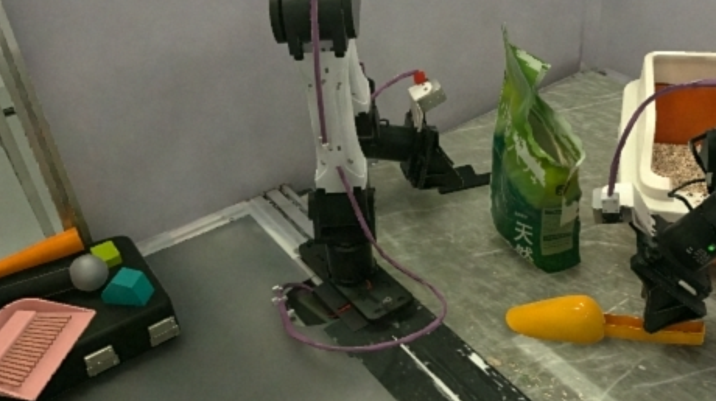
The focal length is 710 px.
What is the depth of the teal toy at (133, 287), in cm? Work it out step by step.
True size ≈ 5.6 cm
Opposite edges: (109, 284), (153, 291)
Apparent size = √((153 - 109)² + (291 - 284)²) = 45 px
Distance from the camera = focal length · true size / apparent size = 710 · 5.6 / 45 = 88.4 cm
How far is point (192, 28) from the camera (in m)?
1.01
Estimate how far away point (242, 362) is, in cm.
88.2
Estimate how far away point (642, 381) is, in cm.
80.8
